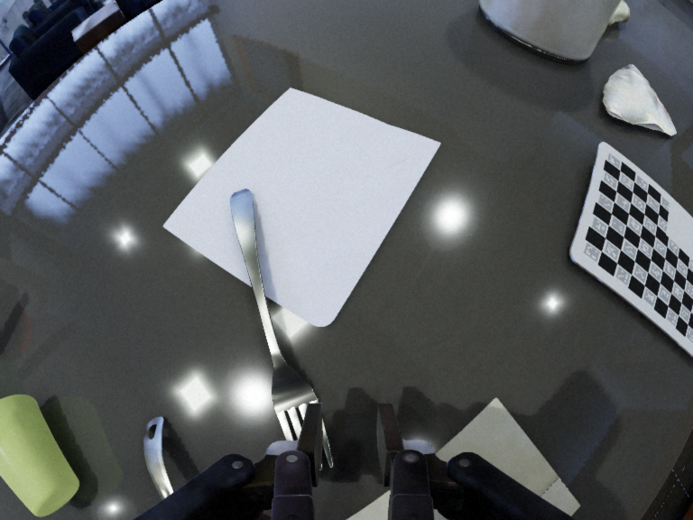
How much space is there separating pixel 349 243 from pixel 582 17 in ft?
1.17

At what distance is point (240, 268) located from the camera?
212 millimetres

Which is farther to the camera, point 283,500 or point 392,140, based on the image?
point 392,140

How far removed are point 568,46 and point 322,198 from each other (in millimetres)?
343

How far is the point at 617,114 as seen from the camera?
0.24 meters

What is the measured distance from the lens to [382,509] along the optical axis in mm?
157

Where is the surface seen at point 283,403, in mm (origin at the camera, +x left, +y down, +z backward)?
(38, 88, -181)

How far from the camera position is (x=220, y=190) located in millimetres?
234

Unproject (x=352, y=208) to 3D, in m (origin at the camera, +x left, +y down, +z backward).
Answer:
(-0.004, -0.036, -0.223)

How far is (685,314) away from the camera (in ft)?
0.56

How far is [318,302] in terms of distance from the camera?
0.20 meters

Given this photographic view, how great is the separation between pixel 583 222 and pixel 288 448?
24.6cm

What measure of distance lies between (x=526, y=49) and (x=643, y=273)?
0.28 metres

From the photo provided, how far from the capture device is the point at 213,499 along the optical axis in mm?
75

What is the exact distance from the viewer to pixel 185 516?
0.06m

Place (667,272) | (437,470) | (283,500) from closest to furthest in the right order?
(283,500), (437,470), (667,272)
